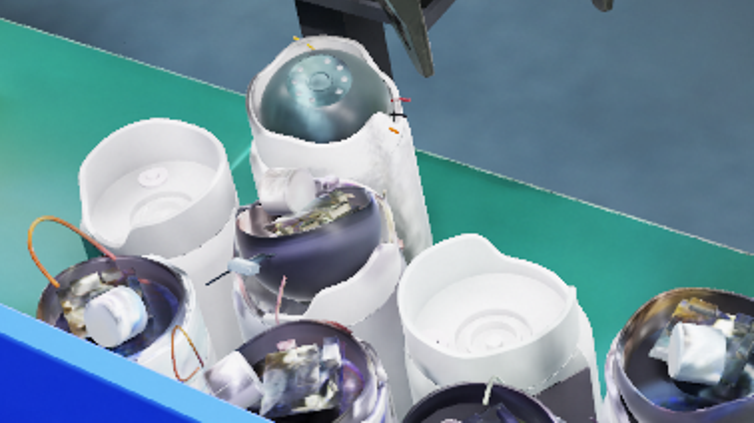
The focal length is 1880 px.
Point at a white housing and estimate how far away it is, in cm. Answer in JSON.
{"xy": [387, 412], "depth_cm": 86.3}
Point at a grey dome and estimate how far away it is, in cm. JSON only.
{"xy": [304, 98], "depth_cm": 101.4}
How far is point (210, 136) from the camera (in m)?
1.028
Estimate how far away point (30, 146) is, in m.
1.243
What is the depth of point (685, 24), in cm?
239.3
